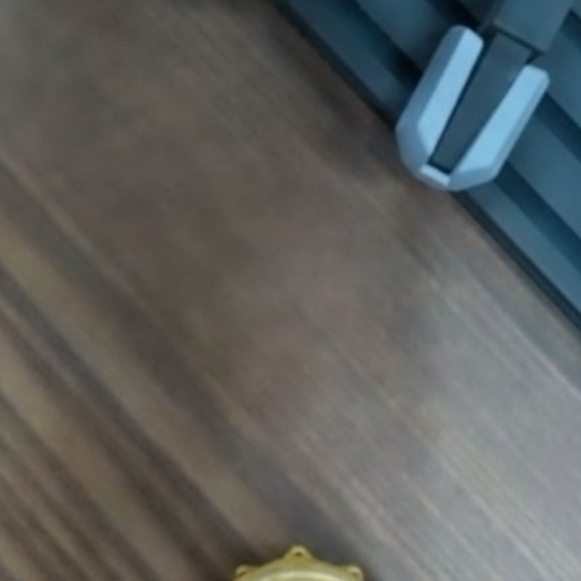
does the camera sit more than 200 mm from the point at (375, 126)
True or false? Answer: true
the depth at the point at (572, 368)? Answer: 260 mm
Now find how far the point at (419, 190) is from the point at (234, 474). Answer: 93 mm
